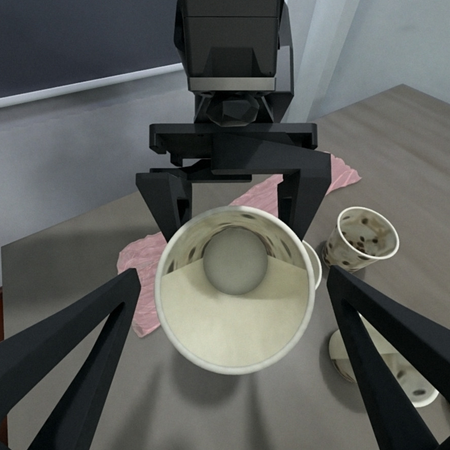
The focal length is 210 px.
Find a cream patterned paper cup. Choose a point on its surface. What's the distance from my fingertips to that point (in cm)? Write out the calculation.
Where the fingertips would meet: pixel (234, 276), depth ≈ 10.7 cm
Cream patterned paper cup: pixel (260, 271), depth ≈ 18.7 cm
Forward = object depth - fingertip depth = 18.7 - 10.7 = 8.0 cm
Right of the fingertips ≈ 2.1 cm
Down from the fingertips ≈ 2.5 cm
Straight-line distance = √(forward² + right² + down²) = √(8.0² + 2.1² + 2.5²) = 8.6 cm
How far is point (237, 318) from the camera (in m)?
0.145
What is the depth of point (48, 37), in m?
0.506
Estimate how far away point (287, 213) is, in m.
0.171
